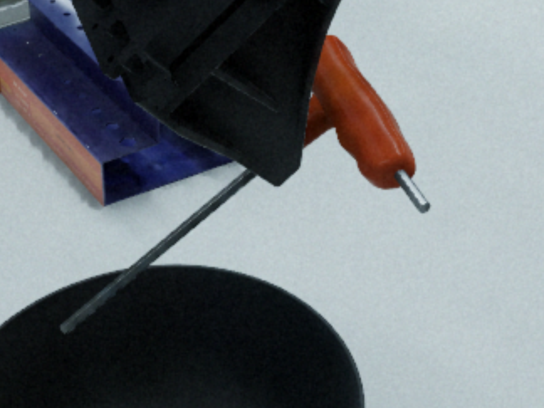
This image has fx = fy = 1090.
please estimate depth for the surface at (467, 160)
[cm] 70.5
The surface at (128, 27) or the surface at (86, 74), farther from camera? surface at (86, 74)
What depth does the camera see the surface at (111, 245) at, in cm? 62.4
